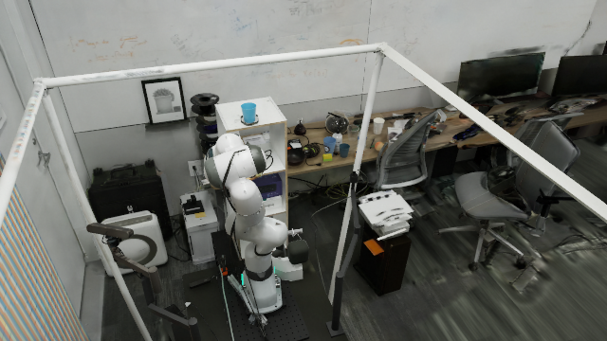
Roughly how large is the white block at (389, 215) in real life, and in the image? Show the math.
True size ≈ 33.3 cm
Edges: (374, 193), (402, 234)
Size in the image = √((402 − 374)² + (234 − 193)²) = 50 px
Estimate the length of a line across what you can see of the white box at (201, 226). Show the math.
True size ≈ 23.1 cm
Edges: (185, 230), (218, 223)
Size in the image = √((218 − 185)² + (230 − 223)²) = 34 px
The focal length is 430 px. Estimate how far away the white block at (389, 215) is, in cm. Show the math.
Distance from the camera = focal length × true size ÷ size in the image = 430 × 33.3 ÷ 50 = 286.4 cm
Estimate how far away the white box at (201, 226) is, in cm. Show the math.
Distance from the camera = focal length × true size ÷ size in the image = 430 × 23.1 ÷ 34 = 292.1 cm
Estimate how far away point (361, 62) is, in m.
3.413
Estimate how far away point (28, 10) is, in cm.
248.5
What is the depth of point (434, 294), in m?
3.053
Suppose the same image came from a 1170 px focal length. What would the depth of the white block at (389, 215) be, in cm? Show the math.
Distance from the camera = focal length × true size ÷ size in the image = 1170 × 33.3 ÷ 50 = 779.2 cm
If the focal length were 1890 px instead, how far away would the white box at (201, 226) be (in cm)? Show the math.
Distance from the camera = focal length × true size ÷ size in the image = 1890 × 23.1 ÷ 34 = 1284.1 cm
